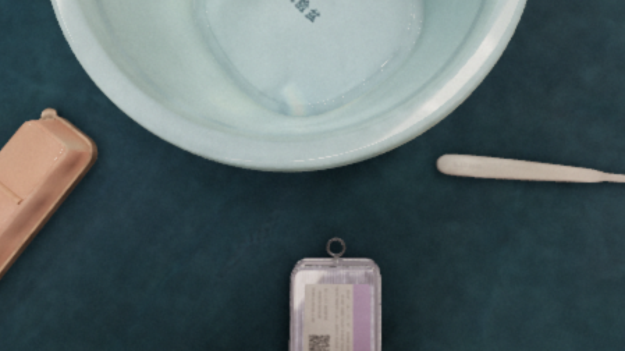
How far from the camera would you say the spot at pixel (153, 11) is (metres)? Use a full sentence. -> The photo places the spot at pixel (153, 11) at a depth of 0.215 m.
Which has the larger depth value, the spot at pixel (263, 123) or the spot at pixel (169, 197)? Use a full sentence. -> From the camera's viewpoint, the farther of the spot at pixel (263, 123) and the spot at pixel (169, 197) is the spot at pixel (169, 197).
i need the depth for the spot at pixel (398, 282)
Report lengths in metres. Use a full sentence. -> The camera depth at the spot at pixel (398, 282) is 0.228 m.
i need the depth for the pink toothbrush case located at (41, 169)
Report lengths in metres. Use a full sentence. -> The photo places the pink toothbrush case located at (41, 169) at a depth of 0.234 m.
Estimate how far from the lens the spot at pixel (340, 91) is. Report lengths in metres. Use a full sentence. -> The range from the camera to the spot at pixel (340, 91) is 0.232 m.
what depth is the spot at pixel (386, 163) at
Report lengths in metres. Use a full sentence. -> The z-distance from the camera to the spot at pixel (386, 163) is 0.231 m.
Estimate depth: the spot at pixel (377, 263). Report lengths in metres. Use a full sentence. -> The distance between the lens and the spot at pixel (377, 263) is 0.230 m.
